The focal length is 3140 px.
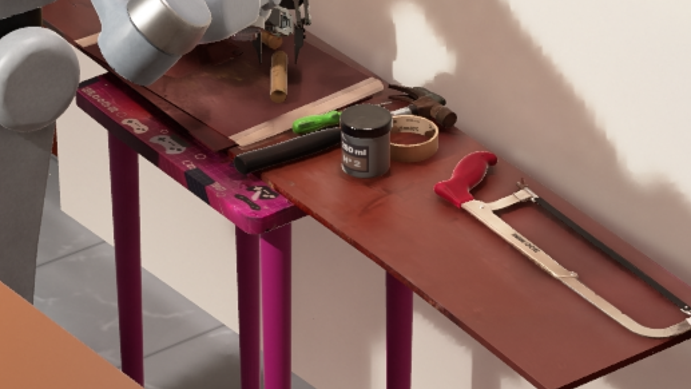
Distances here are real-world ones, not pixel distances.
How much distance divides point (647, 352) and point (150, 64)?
751mm

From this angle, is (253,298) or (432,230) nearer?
(432,230)

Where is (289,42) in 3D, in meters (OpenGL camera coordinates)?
(-0.083, 0.224, -4.613)

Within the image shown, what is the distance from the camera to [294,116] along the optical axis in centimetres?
441.9

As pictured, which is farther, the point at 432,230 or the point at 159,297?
the point at 159,297

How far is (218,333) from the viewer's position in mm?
5210

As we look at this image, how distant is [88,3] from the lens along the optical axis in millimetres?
4738

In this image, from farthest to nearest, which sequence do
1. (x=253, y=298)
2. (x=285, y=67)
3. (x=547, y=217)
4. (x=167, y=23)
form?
(x=253, y=298), (x=285, y=67), (x=547, y=217), (x=167, y=23)

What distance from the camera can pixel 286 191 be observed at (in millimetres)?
4256

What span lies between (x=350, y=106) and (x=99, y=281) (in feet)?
3.358

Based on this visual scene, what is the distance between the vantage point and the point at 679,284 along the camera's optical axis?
4.075 meters

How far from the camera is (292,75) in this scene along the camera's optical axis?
14.844 ft

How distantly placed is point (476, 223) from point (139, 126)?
54.7cm

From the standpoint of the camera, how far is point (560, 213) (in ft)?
13.749

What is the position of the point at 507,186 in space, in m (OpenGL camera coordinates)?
(0.220, 0.011, -4.267)

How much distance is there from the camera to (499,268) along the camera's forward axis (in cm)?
409.4

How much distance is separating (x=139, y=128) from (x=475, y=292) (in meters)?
0.636

